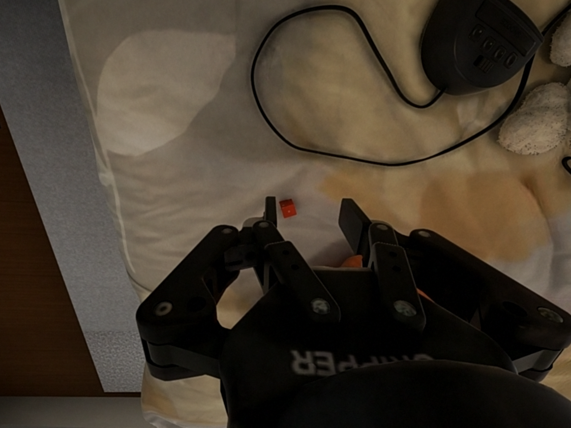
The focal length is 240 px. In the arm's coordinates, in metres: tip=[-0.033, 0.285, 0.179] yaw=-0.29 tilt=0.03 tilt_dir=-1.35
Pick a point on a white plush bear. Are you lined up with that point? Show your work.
White plush bear: at (533, 130)
Going straight down, the gripper lands at: (291, 164)
Offset right in the image ~ 0.222 m
Offset up in the image ~ 0.050 m
Image right, in the arm's axes = (cos(yaw), sin(yaw)) = (cos(-0.29), sin(-0.29)) = (0.958, -0.286)
Image up, in the arm's axes = (-sin(yaw), cos(yaw)) = (0.286, 0.958)
Move = offset right * image right + offset up * image up = 0.222 * (0.958, -0.286) + 0.050 * (0.286, 0.958) = (0.227, -0.016) m
Target = tip + move = (-0.033, 0.285) + (0.227, -0.016) = (0.194, 0.269) m
Length of the move = sqrt(0.227**2 + (-0.016)**2) = 0.228 m
Lined up (within 0.02 m)? 0.228 >= 0.02, so no
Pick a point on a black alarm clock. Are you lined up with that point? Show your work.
Black alarm clock: at (481, 35)
Going straight down, the gripper lands at: (291, 164)
Offset right in the image ~ 0.151 m
Offset up in the image ~ 0.126 m
Image right, in the arm's axes = (cos(yaw), sin(yaw)) = (cos(-0.29), sin(-0.29)) = (0.958, -0.286)
Image up, in the arm's axes = (-sin(yaw), cos(yaw)) = (0.286, 0.958)
Move = offset right * image right + offset up * image up = 0.151 * (0.958, -0.286) + 0.126 * (0.286, 0.958) = (0.181, 0.078) m
Target = tip + move = (-0.033, 0.285) + (0.181, 0.078) = (0.148, 0.363) m
Length of the move = sqrt(0.181**2 + 0.078**2) = 0.197 m
Lined up (within 0.02 m)? 0.197 >= 0.02, so no
